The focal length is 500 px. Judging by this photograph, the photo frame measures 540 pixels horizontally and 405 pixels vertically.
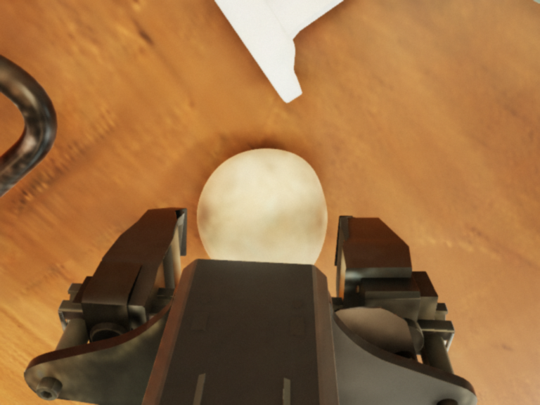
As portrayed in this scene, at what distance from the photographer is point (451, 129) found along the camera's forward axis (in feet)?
0.577

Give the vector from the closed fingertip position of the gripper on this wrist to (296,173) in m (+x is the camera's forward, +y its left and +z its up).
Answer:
(-0.011, -0.011, 0.019)

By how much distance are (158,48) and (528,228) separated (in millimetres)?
157

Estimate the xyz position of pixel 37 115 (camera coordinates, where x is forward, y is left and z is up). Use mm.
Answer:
(128, 60, 23)

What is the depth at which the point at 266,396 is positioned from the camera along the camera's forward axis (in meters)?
0.070

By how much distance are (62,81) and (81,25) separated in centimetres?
2.1

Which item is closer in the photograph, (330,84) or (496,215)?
(330,84)

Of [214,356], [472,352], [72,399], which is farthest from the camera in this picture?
[472,352]

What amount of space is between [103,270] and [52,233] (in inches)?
3.30

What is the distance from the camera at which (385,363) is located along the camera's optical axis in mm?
104

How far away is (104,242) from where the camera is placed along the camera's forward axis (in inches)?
7.87

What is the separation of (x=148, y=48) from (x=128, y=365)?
0.331 ft

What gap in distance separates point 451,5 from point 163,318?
12.8 centimetres

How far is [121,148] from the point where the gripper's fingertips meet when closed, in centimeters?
6.0

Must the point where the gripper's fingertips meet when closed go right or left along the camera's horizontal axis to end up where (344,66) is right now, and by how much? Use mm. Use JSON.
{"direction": "right", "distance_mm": 28}

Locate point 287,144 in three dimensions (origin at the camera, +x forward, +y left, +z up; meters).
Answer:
(0.178, -0.006, 0.021)

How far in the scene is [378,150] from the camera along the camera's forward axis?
0.590ft

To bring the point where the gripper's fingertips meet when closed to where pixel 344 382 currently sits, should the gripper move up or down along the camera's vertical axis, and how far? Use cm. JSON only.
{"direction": "down", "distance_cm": 2.9}

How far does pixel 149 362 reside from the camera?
0.348 ft

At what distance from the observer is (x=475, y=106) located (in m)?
0.172

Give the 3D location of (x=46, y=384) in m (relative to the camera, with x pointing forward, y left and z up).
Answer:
(0.109, 0.049, -0.040)

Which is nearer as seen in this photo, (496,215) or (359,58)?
(359,58)

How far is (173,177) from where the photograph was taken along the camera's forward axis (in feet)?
0.606

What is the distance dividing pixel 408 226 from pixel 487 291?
0.171 feet

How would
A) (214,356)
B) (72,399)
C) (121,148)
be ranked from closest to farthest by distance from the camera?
(214,356) → (72,399) → (121,148)

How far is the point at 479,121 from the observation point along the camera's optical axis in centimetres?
17.4

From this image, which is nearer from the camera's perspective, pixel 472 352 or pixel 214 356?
pixel 214 356
